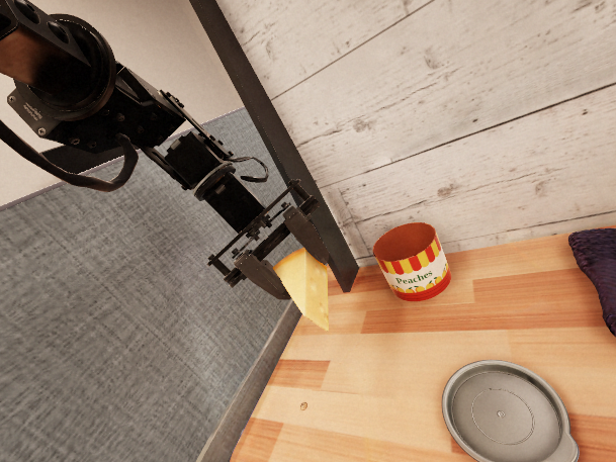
Prompt: The point at [39, 160] vs the yellow cheese wedge at pixel [313, 275], which is nearer the lens?
A. the yellow cheese wedge at pixel [313, 275]
B. the point at [39, 160]
Response: B

Prompt: What's the range from the camera to the point at [174, 145]?
A. 4.8 inches
B. 2.7 inches
C. 8.4 inches
Response: C

Prompt: Seen from the camera, which is farther off, the point at [21, 349] or the point at [84, 225]?
A. the point at [21, 349]
B. the point at [84, 225]
Response: B

Prompt: What's the distance from my viewpoint to the point at [69, 372]?
A. 8.1 inches
B. 5.7 inches
C. 11.6 inches
Response: A

Prompt: How much distance separates the camera from the point at [303, 281]?
A. 12.3 inches
B. 8.5 inches
C. 5.9 inches
D. 17.8 inches
Response: B

